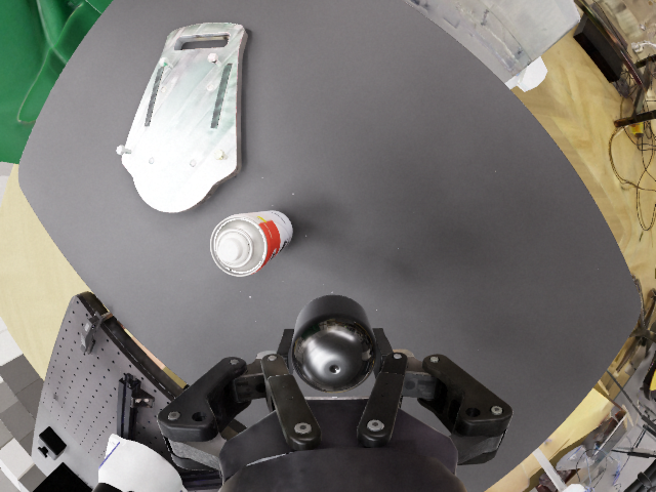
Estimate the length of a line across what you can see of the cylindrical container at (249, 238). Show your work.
Physical span ≈ 4.9 cm
Opposite edges: (230, 216), (269, 260)
Apparent span = √((269 − 230)² + (260 − 216)²) = 59 px
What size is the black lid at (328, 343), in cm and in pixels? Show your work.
Physical span ≈ 4.7 cm
Opposite edges: (292, 343), (376, 343)
Apparent span = 376 − 292 = 84 px
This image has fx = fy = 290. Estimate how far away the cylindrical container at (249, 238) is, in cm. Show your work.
Distance = focal length × physical span / apparent span = 290 × 4.9 / 59 = 24.1 cm
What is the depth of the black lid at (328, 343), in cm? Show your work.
Distance = focal length × physical span / apparent span = 290 × 4.7 / 84 = 16.2 cm
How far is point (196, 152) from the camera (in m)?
0.339
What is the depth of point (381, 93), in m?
0.344
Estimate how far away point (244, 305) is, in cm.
38.7
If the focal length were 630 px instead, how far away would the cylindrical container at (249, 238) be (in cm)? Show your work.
Distance = focal length × physical span / apparent span = 630 × 4.9 / 59 = 52.3 cm
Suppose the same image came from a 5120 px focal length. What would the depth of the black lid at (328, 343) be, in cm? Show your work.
Distance = focal length × physical span / apparent span = 5120 × 4.7 / 84 = 286.5 cm
